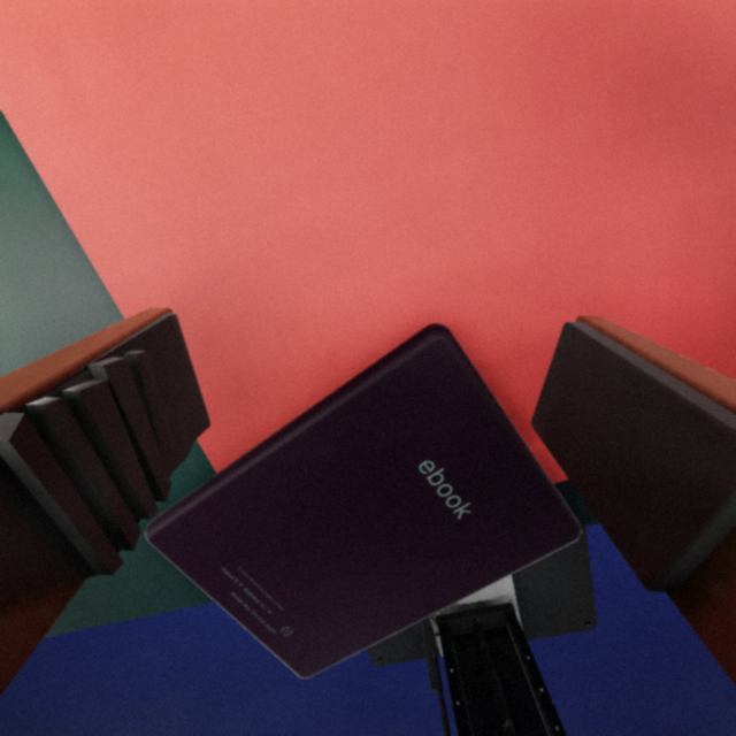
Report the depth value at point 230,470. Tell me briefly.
The range from the camera to point 230,470 is 5.1 inches.
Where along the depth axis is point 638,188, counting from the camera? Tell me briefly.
From where the picture was taken, point 638,188 is about 4.1 inches away.
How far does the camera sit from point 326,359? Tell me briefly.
Relative to the camera, point 326,359 sits at a depth of 4.8 inches.
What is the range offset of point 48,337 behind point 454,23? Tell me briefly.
Subtracting the depth of point 454,23 from that of point 48,337 gives 1.2 inches.
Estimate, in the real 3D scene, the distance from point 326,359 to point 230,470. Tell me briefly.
Point 326,359 and point 230,470 sit about 2.4 inches from each other.
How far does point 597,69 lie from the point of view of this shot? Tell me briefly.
From the lens, point 597,69 is about 3.8 inches away.
